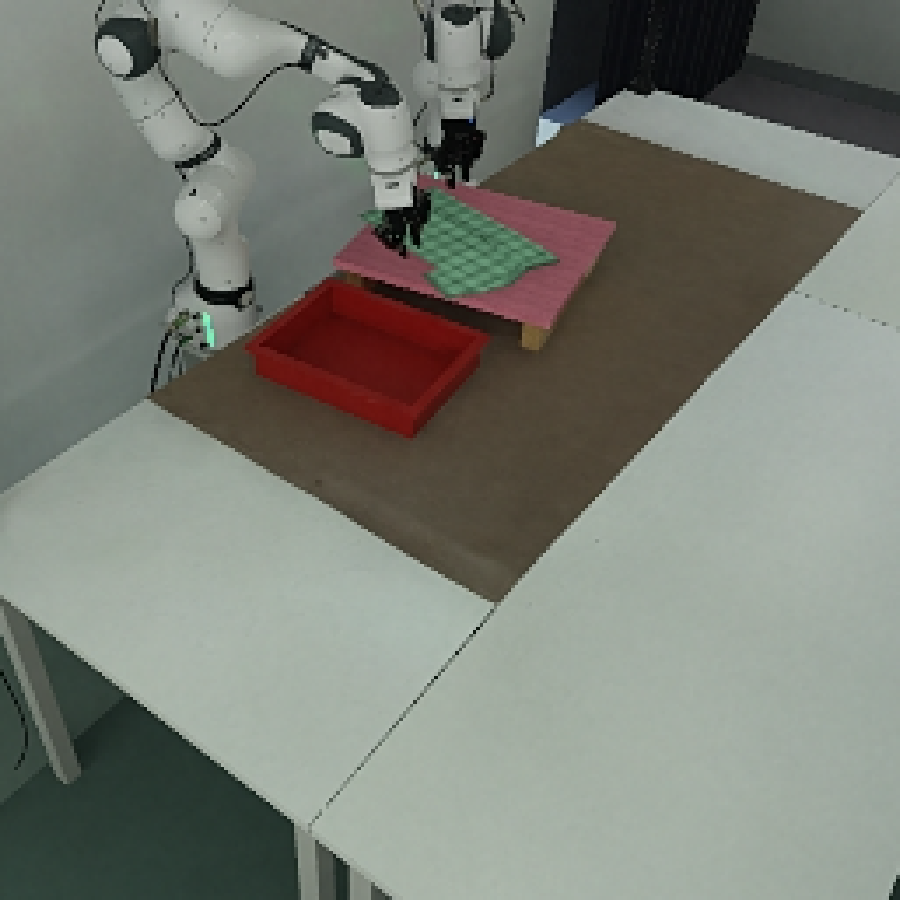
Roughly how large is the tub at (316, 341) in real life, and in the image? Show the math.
Physical size ≈ 37.8 cm
Opposite edges: (280, 316), (455, 389)
Size in pixels = sqrt((455 - 280)^2 + (389 - 316)^2) = 190 px
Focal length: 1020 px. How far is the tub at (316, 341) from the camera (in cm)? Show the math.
Depth = focal length * physical size / size in pixels = 1020 * 37.8 / 190 = 202.9 cm
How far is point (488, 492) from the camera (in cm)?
176.8
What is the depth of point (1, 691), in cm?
233.1
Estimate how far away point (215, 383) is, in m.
1.97
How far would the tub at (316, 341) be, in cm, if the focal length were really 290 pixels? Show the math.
Depth = focal length * physical size / size in pixels = 290 * 37.8 / 190 = 57.7 cm
